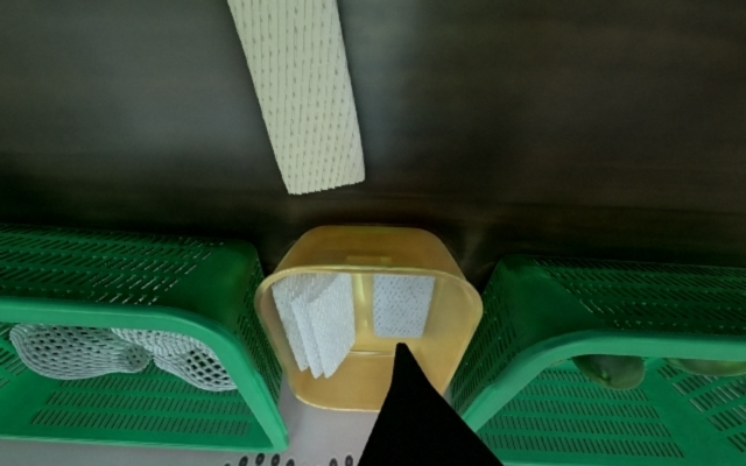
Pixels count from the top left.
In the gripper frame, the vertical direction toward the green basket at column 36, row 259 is up.
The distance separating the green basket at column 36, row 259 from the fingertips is 10 in.
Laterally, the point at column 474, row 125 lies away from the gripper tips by 2 in to the right.
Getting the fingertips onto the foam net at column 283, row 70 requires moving 3 in to the left, 6 in up and 3 in forward.
